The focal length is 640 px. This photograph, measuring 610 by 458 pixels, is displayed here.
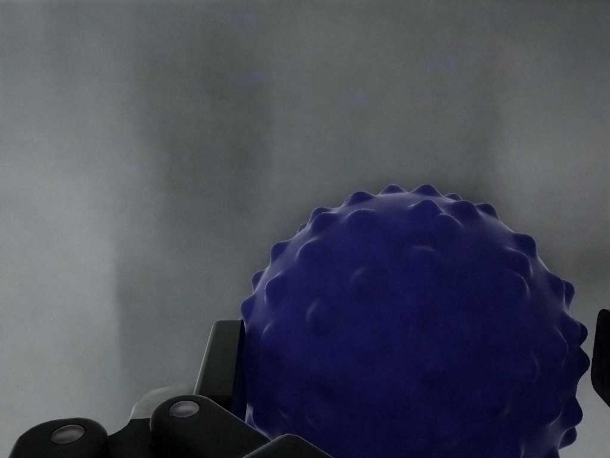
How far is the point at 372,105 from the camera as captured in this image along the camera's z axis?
0.189m

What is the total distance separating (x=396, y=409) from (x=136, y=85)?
117 mm

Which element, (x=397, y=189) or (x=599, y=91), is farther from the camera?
(x=599, y=91)

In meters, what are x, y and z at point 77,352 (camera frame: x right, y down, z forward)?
(-0.072, 0.039, 0.204)

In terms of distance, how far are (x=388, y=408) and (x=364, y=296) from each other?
0.073 feet

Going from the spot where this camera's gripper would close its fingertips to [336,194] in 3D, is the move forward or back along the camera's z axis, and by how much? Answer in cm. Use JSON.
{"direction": "forward", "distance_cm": 2.6}

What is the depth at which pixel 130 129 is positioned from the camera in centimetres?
18.7

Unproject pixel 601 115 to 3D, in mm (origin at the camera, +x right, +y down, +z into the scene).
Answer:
(89, -34, 194)

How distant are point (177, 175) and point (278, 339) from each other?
74mm

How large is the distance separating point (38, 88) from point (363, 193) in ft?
0.322

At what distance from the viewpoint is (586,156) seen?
197 mm

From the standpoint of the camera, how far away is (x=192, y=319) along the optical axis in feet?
0.667

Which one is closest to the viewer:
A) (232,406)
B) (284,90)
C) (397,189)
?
(232,406)

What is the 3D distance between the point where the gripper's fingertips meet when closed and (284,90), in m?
0.075

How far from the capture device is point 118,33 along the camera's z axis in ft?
0.589

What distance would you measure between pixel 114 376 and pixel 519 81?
6.09 inches

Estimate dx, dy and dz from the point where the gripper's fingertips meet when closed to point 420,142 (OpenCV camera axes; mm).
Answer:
(7, -51, 23)

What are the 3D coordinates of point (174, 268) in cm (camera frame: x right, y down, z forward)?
(-4.0, 1.2, 19.8)

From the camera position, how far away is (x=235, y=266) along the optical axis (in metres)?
0.199

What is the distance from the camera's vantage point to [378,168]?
19.4 cm

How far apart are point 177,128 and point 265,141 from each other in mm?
26

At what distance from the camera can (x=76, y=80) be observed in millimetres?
182

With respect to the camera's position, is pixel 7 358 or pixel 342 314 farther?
pixel 7 358

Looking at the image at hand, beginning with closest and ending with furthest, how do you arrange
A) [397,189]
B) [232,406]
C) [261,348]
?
[232,406]
[261,348]
[397,189]

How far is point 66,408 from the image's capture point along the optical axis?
20.9 centimetres

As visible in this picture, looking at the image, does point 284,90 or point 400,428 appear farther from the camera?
point 284,90

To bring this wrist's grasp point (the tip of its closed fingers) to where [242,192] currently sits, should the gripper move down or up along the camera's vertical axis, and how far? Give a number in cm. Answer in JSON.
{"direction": "up", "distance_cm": 3.6}
